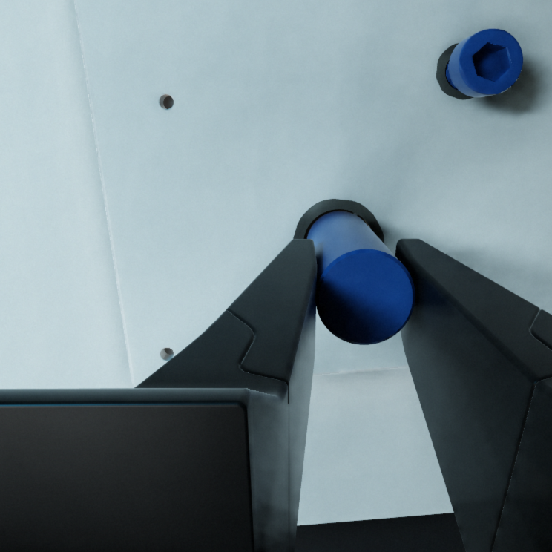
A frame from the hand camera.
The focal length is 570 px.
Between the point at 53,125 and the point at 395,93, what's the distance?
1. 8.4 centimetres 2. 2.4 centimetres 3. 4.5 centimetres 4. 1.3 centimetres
1. 8.4 centimetres
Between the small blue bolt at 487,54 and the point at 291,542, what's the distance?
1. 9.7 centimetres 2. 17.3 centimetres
1. 9.7 centimetres
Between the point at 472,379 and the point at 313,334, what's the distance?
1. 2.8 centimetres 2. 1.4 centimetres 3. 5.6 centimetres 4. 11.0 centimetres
1. 2.8 centimetres
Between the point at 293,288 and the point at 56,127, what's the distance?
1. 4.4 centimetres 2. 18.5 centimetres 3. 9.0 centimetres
3. 9.0 centimetres
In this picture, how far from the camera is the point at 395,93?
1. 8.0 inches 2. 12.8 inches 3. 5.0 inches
3. 5.0 inches
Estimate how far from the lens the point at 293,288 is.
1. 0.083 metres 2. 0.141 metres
1. 0.083 metres
